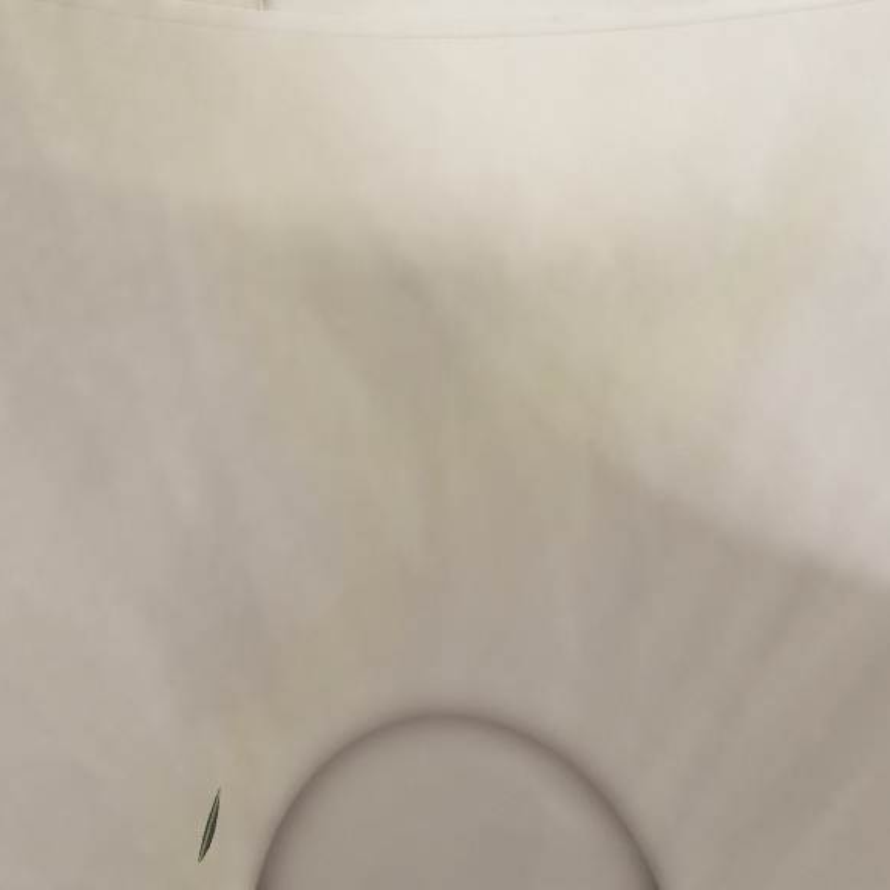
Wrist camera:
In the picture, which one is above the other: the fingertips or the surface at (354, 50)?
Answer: The surface at (354, 50) appears above the fingertips in the picture.
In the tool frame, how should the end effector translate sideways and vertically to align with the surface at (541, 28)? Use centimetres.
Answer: It's 0.8 centimetres to the right and 9.9 centimetres up in the gripper's frame.
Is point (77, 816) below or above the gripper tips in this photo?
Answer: In the photo, point (77, 816) is below the gripper tips.
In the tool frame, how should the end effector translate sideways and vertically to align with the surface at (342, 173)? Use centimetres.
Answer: To line the gripper up with the surface at (342, 173) in its own frame, it should move 1.5 centimetres to the left and 8.4 centimetres up.
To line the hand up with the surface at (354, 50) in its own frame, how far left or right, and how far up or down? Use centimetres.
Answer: The in-plane displacement from the gripper axis to the surface at (354, 50) amounts to 1.3 centimetres to the left and 9.7 centimetres up.
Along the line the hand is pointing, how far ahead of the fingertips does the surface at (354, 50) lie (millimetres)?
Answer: 7 millimetres ahead.
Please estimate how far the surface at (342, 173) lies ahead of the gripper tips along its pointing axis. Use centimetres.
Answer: Around 0.6 centimetres to go.
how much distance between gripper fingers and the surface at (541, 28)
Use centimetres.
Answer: That's about 10.0 centimetres.
